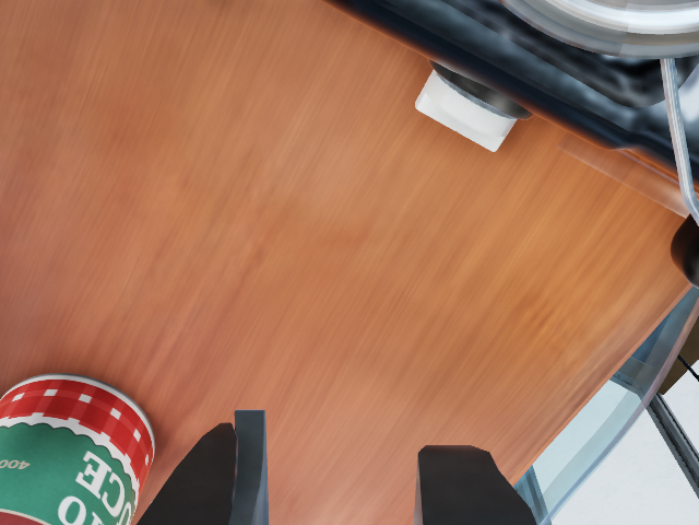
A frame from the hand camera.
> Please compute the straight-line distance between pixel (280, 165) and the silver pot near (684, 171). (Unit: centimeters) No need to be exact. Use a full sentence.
Going straight from pixel (280, 165) to the silver pot near (684, 171) covers 13 cm.
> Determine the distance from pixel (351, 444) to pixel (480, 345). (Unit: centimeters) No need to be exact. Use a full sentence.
Pixel (480, 345) lies at a distance from pixel (351, 444) of about 7 cm.
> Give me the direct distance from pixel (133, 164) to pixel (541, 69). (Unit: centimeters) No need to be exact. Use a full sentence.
A straight line from pixel (133, 164) to pixel (541, 69) would be 13 cm long.
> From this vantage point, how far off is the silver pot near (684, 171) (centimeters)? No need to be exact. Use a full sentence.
In camera coordinates, the silver pot near (684, 171) has a depth of 15 cm.
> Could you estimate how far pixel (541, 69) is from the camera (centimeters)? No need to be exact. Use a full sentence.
Pixel (541, 69) is at a depth of 18 cm.
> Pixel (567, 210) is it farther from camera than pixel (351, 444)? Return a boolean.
False
